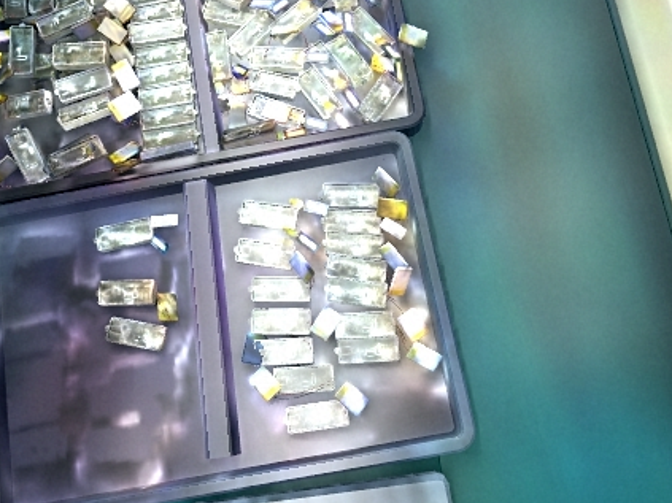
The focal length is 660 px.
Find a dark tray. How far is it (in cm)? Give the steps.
Pixel: (81, 387)
Endpoints: (178, 171), (235, 491)
Size in pixels = sqrt((235 - 178)^2 + (491 - 171)^2) = 325 px
Physical size: about 32.2 cm
Distance = focal length * physical size / size in pixels = 660 * 32.2 / 325 = 65.4 cm
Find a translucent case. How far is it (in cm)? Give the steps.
Pixel: (140, 295)
Endpoints: (100, 285), (177, 305)
Size in pixels = sqrt((177 - 100)^2 + (305 - 285)^2) = 80 px
Physical size: about 8.4 cm
Distance = focal length * physical size / size in pixels = 660 * 8.4 / 80 = 69.3 cm
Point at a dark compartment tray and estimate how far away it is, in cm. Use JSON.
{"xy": [51, 135], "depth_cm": 73.2}
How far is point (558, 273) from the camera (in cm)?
67.2
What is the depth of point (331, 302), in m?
0.661
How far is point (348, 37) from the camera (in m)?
0.732
